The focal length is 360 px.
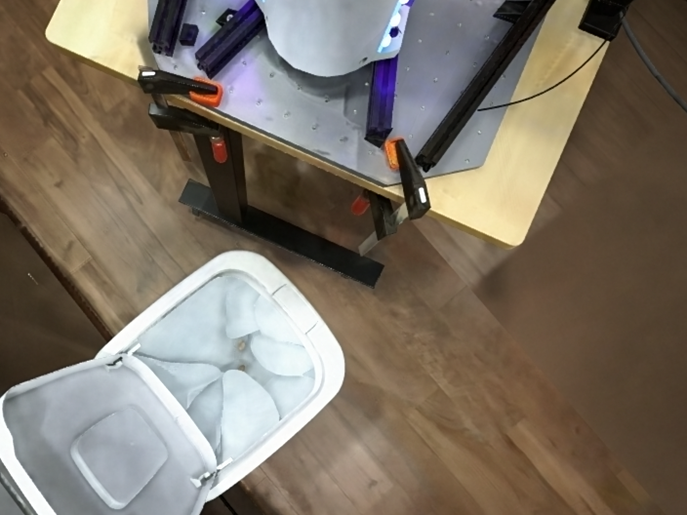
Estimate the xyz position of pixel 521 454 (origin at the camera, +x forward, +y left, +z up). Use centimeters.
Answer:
(124.7, -52.7, -64.8)

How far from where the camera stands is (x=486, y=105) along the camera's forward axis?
55.6 centimetres

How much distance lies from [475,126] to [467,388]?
3.114ft

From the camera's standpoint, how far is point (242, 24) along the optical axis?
46.8 centimetres

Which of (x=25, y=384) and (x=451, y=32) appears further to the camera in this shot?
(x=451, y=32)

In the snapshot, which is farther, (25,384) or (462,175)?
(462,175)

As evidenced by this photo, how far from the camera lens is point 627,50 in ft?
5.482

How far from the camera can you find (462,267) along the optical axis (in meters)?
1.338

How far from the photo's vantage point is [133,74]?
17.95 inches

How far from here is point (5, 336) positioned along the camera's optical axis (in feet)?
1.661

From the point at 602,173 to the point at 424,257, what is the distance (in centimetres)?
68.0

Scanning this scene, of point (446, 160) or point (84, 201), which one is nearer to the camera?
point (446, 160)

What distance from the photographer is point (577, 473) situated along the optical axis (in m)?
1.279

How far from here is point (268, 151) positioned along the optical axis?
125.8cm

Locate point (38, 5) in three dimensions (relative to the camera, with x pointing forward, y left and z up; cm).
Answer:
(116.4, 108.2, 87.3)

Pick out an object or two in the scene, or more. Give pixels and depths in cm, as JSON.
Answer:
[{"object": "white open bin", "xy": [204, 350], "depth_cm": 79.2}]

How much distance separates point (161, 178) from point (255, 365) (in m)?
0.703

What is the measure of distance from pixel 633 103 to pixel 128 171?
5.728ft
